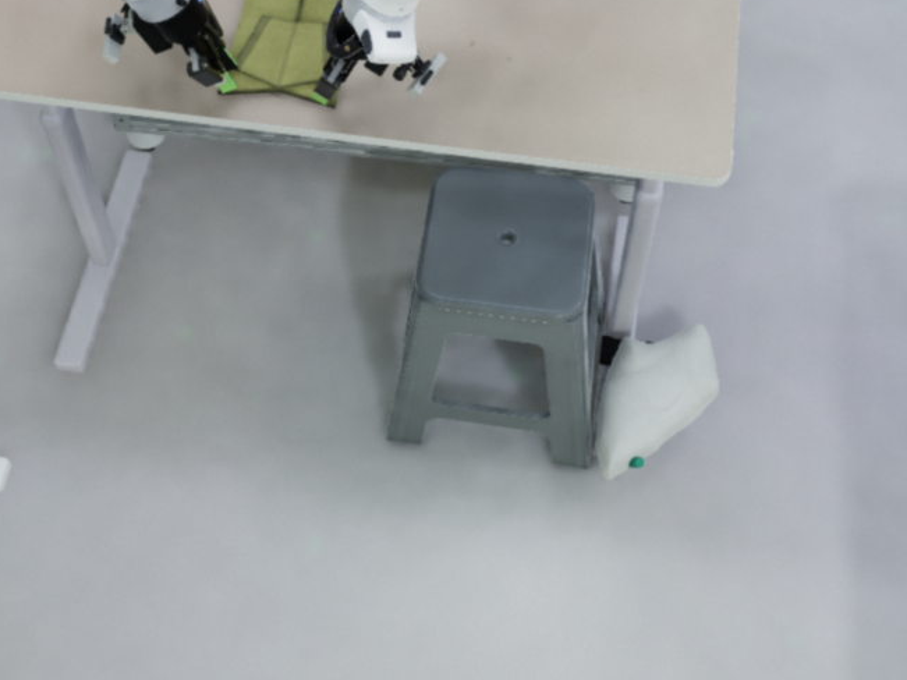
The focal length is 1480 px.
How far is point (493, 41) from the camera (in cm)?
215.8
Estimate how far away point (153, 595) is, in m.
2.625
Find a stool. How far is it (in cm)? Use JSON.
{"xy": [532, 269], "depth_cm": 242.8}
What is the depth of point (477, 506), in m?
2.678
